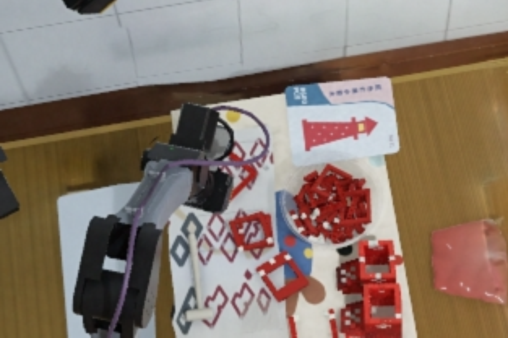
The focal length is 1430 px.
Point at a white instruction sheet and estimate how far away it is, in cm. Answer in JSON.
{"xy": [234, 272], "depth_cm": 231.8}
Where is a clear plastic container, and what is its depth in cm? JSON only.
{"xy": [348, 163], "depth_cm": 237.2}
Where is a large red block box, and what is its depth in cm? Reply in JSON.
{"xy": [346, 277], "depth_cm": 230.0}
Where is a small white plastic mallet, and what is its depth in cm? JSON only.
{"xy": [198, 314], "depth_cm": 226.3}
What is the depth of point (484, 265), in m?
2.589
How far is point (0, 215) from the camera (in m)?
2.609
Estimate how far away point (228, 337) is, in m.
2.265
